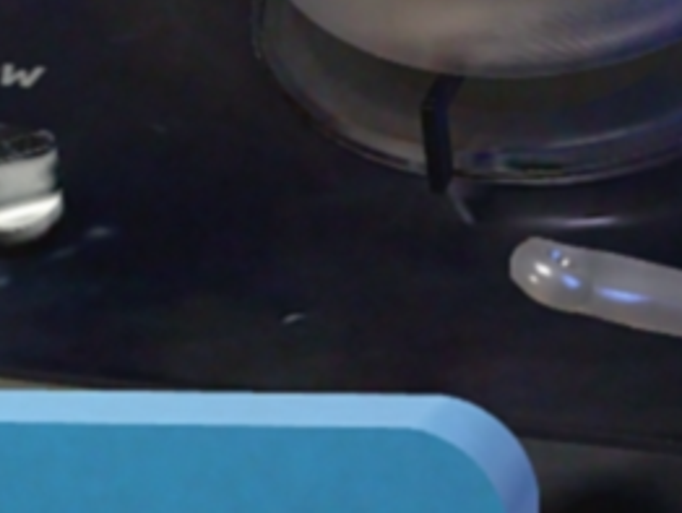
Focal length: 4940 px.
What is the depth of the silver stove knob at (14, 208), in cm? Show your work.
Physical size ≈ 4.1 cm
Endpoints: (1, 143), (24, 257)
Size in pixels = √((24 - 1)² + (257 - 143)²) = 116 px
Distance from the camera = focal length · physical size / size in pixels = 4940 · 4.1 / 116 = 174.6 cm
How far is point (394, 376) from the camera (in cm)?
167.6
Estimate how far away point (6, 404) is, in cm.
86.0
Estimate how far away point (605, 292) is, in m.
1.393
